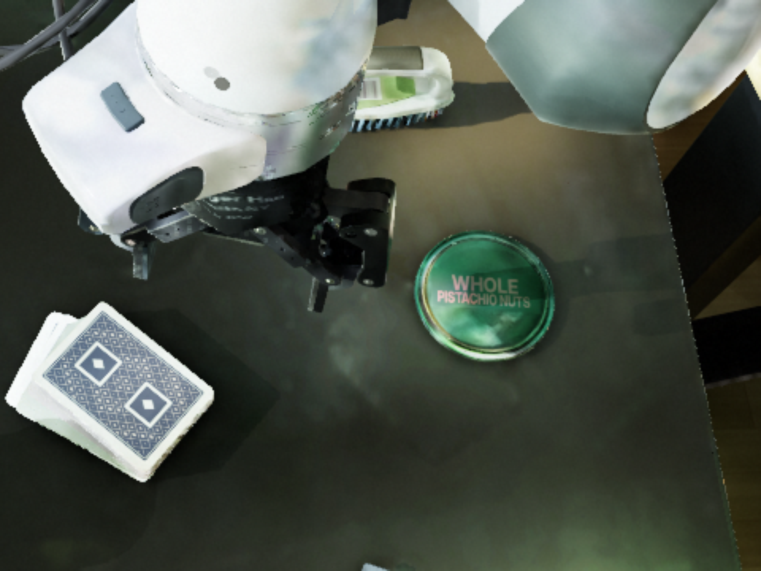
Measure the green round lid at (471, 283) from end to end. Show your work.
Actual span: about 8.8 cm
Edges: (434, 246), (534, 346)
Span in the image = sqrt((534 - 434)^2 + (346 - 246)^2) = 141 px
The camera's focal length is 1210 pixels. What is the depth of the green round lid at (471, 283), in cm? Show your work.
Depth = focal length * actual span / span in the image = 1210 * 8.8 / 141 = 75.5 cm
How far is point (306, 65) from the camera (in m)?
0.414
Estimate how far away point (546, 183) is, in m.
0.798
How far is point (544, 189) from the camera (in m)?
0.796
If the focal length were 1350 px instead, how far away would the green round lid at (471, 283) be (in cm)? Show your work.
Depth = focal length * actual span / span in the image = 1350 * 8.8 / 141 = 84.3 cm
